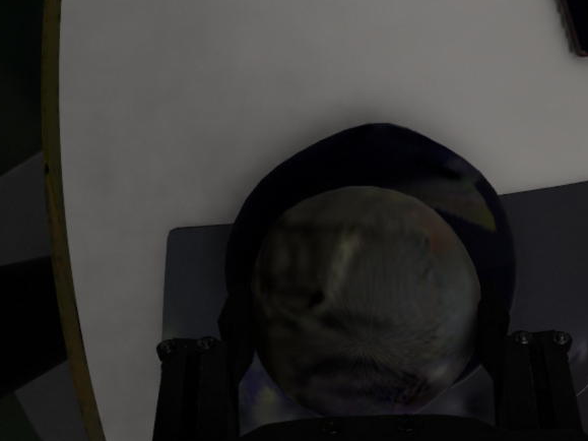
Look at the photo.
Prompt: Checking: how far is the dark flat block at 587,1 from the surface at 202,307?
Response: roughly 0.228 metres

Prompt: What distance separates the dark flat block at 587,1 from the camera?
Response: That's 0.188 metres.

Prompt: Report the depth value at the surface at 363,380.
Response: Approximately 0.130 metres.

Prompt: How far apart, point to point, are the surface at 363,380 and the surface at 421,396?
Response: My estimate is 0.020 metres.

